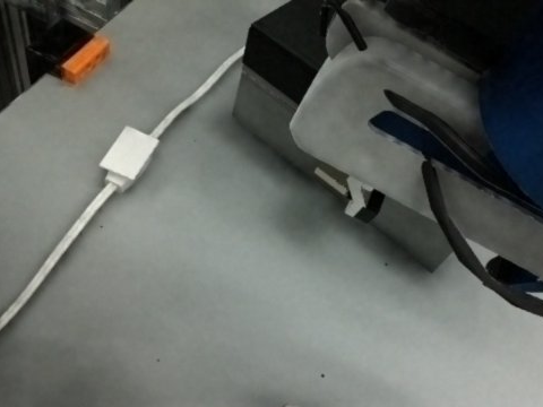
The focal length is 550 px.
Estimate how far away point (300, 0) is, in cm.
49.9
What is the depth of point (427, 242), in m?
0.495
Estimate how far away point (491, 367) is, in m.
0.477
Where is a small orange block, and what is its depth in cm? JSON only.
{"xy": [76, 71], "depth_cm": 50.9}
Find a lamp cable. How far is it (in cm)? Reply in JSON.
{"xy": [36, 280], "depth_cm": 40.3}
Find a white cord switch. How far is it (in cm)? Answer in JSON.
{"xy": [138, 155], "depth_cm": 46.5}
